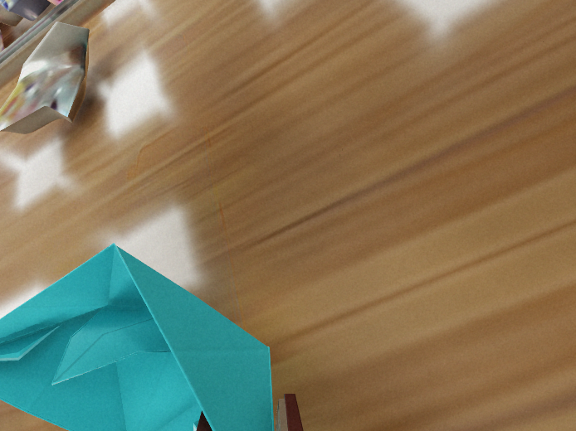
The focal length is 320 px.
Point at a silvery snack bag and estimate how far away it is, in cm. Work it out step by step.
Pixel: (49, 82)
Edge pixels: (24, 134), (85, 28)
Apparent span = √((85 - 24)² + (134 - 28)²) = 122 px
True span ≈ 14.9 cm
Depth = focal length × true span / apparent span = 320 × 14.9 / 122 = 39.1 cm
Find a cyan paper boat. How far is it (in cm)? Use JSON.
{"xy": [93, 323], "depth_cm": 15.5}
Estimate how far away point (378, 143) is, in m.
0.207
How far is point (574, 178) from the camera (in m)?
0.156
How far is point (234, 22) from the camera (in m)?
0.325
